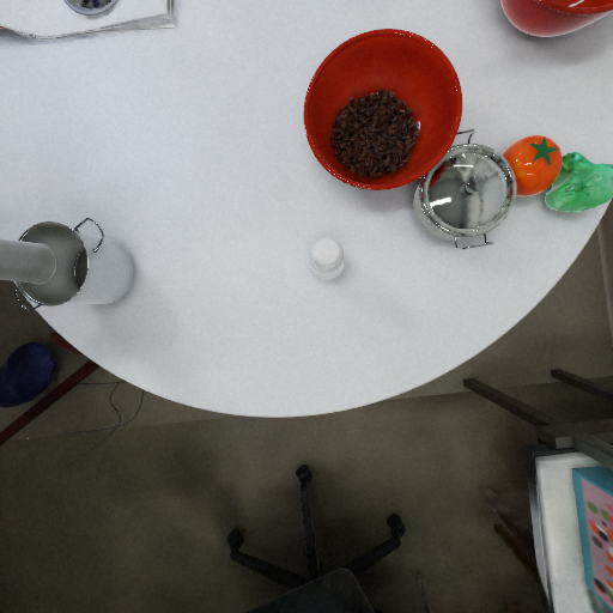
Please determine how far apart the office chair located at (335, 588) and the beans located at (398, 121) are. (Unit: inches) about 38.7 inches
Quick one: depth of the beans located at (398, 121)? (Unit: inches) about 11.8 inches
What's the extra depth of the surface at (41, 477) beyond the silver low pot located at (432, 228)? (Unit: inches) about 35.1 inches
